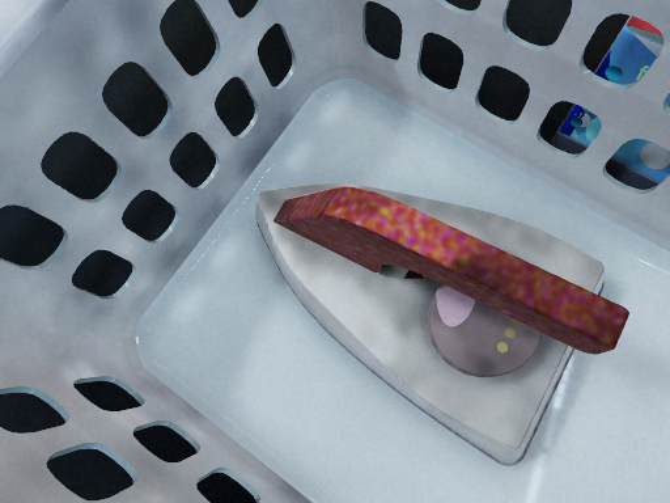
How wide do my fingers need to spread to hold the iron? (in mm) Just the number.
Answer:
67
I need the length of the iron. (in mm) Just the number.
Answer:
107
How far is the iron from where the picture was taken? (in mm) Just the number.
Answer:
160
